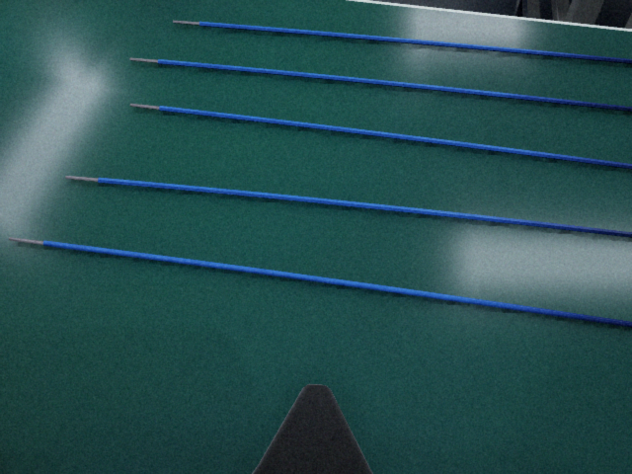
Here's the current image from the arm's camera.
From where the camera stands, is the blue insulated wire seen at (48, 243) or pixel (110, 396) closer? Pixel (110, 396).
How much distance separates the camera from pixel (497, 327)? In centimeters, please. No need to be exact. About 15 cm.
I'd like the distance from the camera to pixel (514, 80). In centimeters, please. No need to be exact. About 21 cm.
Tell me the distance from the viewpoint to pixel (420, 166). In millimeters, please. About 183 mm.
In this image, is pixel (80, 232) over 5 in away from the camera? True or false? True.
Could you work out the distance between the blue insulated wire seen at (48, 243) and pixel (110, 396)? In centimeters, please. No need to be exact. About 5 cm.
